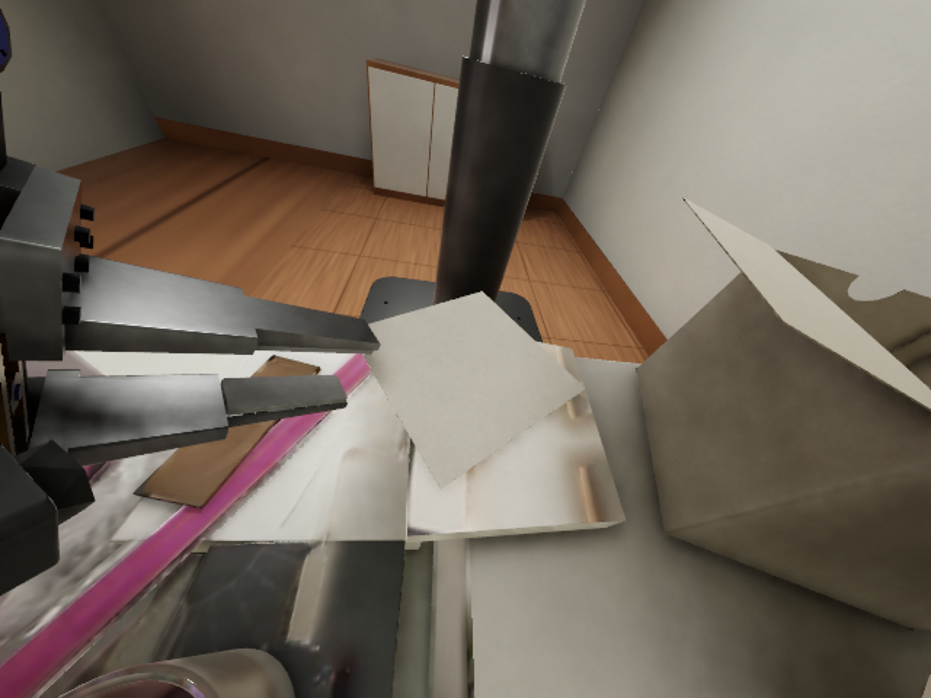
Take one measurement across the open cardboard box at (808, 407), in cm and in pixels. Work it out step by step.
True size ~ 14.3 cm
Edges: (747, 565), (851, 298)
Size in the image = sqrt((851 - 747)**2 + (565 - 298)**2) = 287 px
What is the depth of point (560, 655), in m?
0.097
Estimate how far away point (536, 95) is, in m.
0.371
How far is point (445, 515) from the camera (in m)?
0.105
